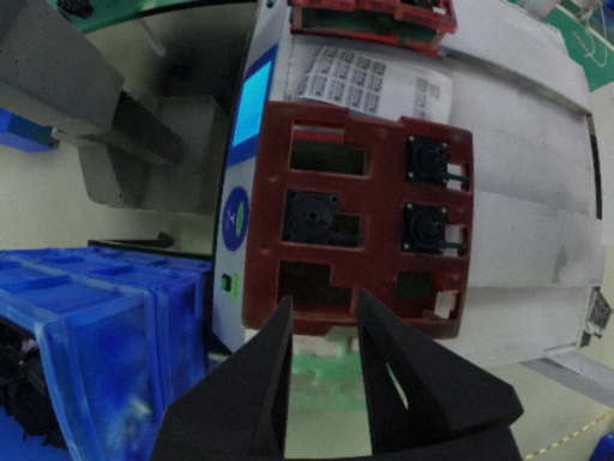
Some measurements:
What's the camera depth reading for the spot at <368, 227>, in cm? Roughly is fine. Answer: 23cm
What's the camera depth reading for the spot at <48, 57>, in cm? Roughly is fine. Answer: 29cm
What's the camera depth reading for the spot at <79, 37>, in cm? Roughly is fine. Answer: 35cm
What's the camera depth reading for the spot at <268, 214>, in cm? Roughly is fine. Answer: 23cm
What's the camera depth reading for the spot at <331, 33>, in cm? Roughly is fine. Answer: 30cm
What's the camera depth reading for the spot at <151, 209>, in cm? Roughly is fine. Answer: 100cm
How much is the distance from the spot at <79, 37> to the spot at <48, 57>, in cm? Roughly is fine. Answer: 10cm
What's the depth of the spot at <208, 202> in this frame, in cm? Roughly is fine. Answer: 109cm
